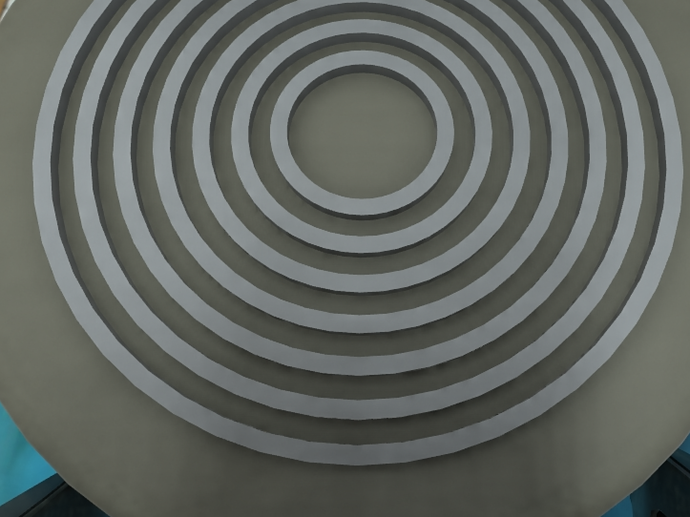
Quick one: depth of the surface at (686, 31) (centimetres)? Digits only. 8.4
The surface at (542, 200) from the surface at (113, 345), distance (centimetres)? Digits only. 6.1
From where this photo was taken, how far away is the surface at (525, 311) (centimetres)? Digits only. 6.9
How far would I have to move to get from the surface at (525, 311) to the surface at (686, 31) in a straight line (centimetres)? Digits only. 5.4
